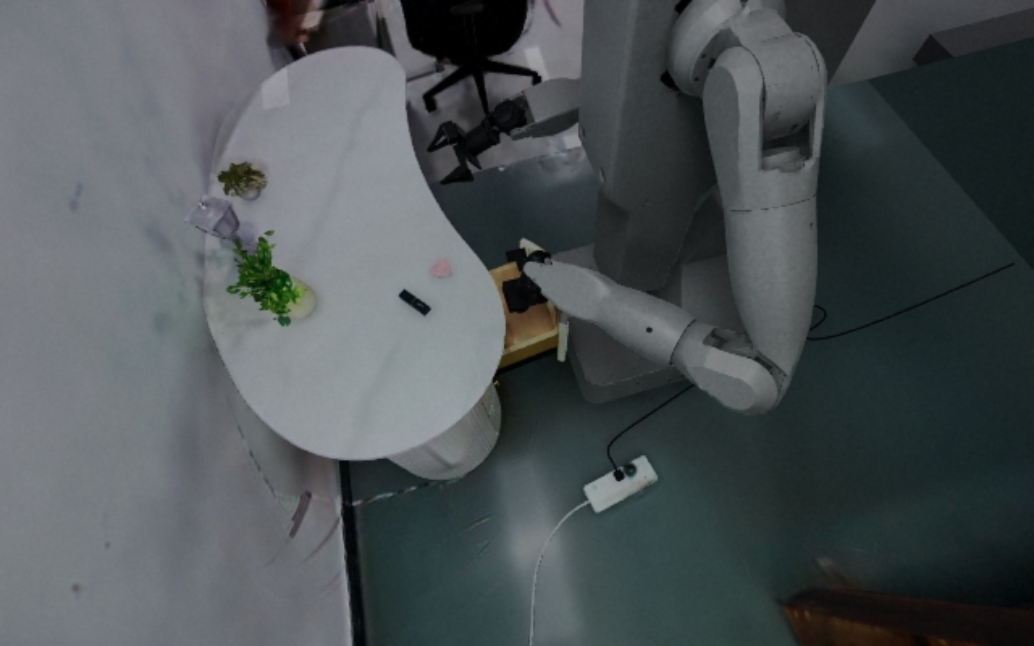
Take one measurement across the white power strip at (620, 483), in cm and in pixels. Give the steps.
True span ≈ 23.0 cm
Edge pixels: (589, 500), (652, 466)
Span in pixels = √((652 - 589)² + (500 - 466)²) = 72 px
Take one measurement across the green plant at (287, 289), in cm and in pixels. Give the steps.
True span ≈ 17.4 cm
Edge pixels: (242, 261), (316, 307)
Span in pixels = √((316 - 242)² + (307 - 261)²) = 87 px
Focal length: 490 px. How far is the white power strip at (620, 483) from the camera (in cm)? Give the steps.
Distance from the camera = focal length · true span / span in pixels = 490 · 23.0 / 72 = 156.5 cm
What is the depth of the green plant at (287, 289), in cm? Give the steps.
Distance from the camera = focal length · true span / span in pixels = 490 · 17.4 / 87 = 98.0 cm
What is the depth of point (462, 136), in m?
1.113
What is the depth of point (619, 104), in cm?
75.2
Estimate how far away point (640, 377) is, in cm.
149.6
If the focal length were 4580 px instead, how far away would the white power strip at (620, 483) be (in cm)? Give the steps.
Distance from the camera = focal length · true span / span in pixels = 4580 · 23.0 / 72 = 1463.1 cm
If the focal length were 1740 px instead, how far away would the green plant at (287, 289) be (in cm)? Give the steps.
Distance from the camera = focal length · true span / span in pixels = 1740 · 17.4 / 87 = 348.0 cm
